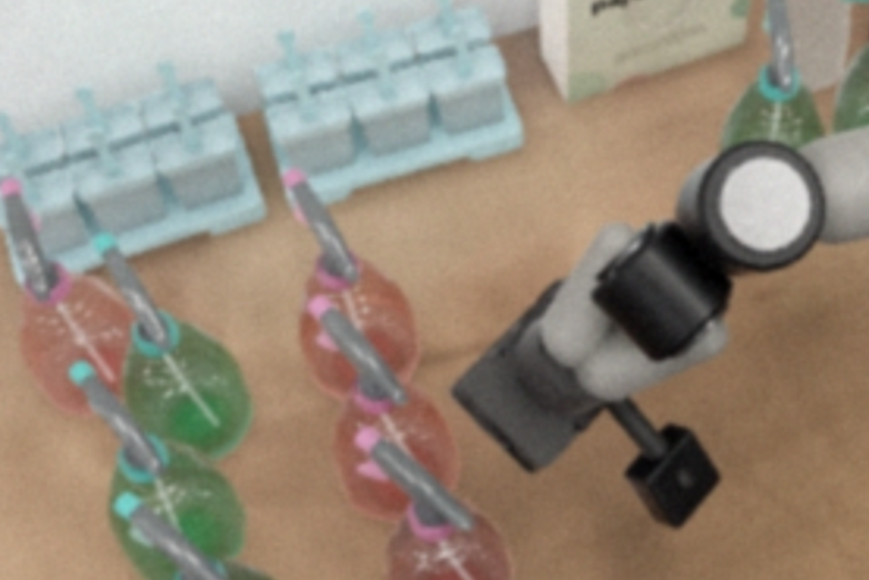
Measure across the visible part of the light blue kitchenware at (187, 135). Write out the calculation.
Real size ~ 6.3 cm
Opposite edges: (150, 147), (228, 122)
Apparent size = sqrt((228 - 150)**2 + (147 - 122)**2) = 82 px
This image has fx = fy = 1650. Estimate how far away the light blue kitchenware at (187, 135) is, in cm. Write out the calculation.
Distance from the camera = focal length * real size / apparent size = 1650 * 6.3 / 82 = 126.8 cm
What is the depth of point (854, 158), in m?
0.806
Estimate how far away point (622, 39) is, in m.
1.348
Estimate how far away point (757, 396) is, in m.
1.246
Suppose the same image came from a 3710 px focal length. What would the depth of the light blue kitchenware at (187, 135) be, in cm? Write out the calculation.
Distance from the camera = focal length * real size / apparent size = 3710 * 6.3 / 82 = 285.0 cm
